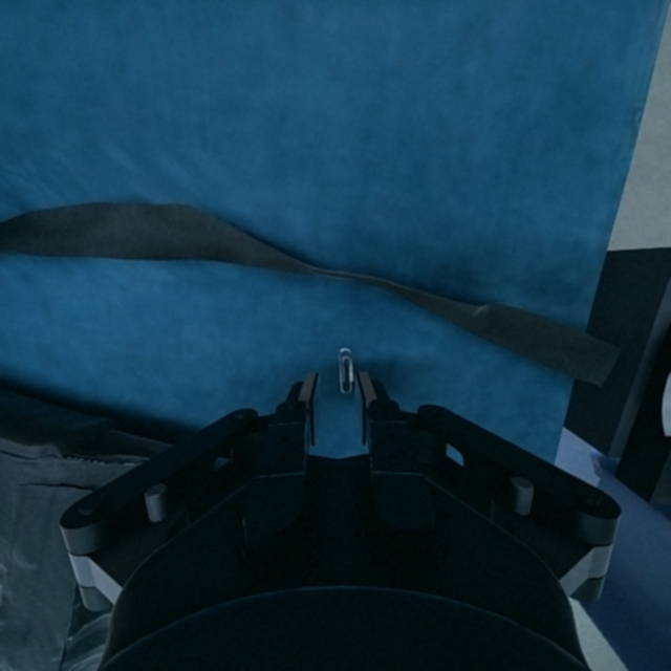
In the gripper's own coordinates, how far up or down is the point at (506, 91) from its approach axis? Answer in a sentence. Shift 153 mm up.
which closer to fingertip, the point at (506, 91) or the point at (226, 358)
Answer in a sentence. It would be the point at (226, 358).
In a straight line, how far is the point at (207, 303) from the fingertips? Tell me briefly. About 94 mm straight-line.
